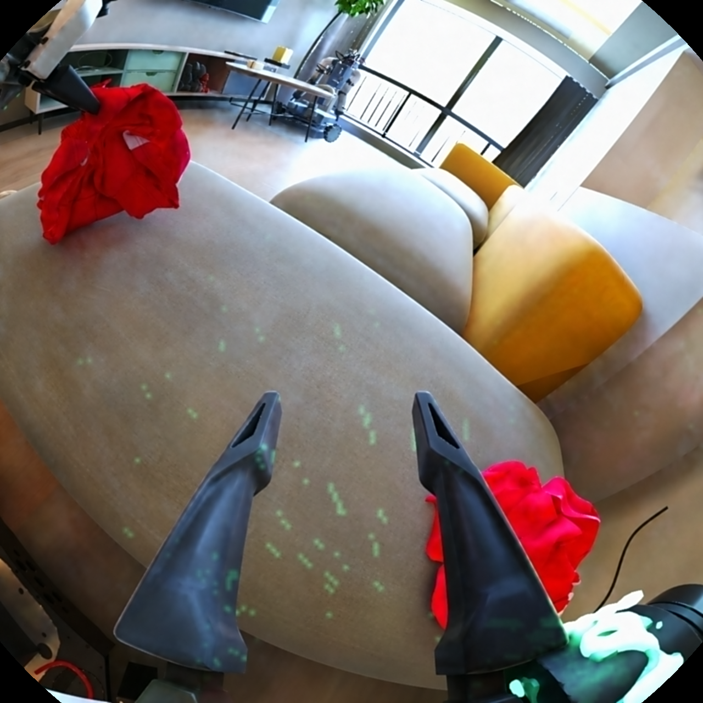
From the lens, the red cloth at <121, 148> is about 21.5 centimeters away.
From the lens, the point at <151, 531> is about 18.1 centimeters away.
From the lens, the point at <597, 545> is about 51.9 centimeters away.
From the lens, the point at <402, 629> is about 20.4 centimeters away.
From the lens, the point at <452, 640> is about 3.6 centimeters away.
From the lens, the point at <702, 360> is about 33.0 centimeters away.
